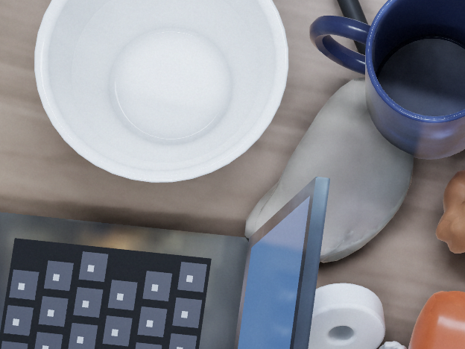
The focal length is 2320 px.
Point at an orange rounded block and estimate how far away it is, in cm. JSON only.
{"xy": [445, 329], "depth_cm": 128.6}
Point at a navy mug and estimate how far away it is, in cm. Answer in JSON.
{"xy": [430, 97], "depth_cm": 136.7}
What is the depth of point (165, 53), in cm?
137.9
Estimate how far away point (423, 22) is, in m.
1.34
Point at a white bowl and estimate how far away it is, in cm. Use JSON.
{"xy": [168, 100], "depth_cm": 137.4}
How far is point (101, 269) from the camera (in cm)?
134.5
